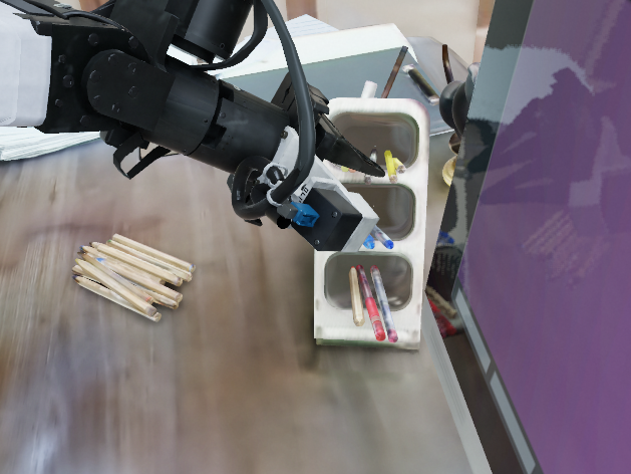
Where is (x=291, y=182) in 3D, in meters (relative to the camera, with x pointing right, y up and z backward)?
(-0.014, 0.032, -0.404)

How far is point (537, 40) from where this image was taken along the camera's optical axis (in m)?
0.36

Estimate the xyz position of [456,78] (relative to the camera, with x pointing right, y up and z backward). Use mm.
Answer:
(214, 239, -1037)

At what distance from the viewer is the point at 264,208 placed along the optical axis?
42.6cm

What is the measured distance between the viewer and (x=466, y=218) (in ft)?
1.55

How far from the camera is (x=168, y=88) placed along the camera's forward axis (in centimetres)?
40.2

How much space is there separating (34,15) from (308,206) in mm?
179

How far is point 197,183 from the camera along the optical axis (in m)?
0.88

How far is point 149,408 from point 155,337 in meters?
0.08

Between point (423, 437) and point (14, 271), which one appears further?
point (14, 271)

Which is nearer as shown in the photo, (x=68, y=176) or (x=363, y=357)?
(x=363, y=357)

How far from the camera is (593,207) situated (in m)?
0.32

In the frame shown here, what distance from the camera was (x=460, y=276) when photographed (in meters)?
0.49

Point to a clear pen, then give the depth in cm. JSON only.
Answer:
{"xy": [387, 312], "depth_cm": 63.1}

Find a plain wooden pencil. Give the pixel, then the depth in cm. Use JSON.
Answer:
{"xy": [143, 249], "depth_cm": 77.7}

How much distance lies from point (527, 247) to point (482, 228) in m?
0.06

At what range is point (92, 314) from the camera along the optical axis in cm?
71.9

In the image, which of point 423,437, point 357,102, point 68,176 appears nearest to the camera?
point 423,437

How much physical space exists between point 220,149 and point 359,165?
11.1 centimetres
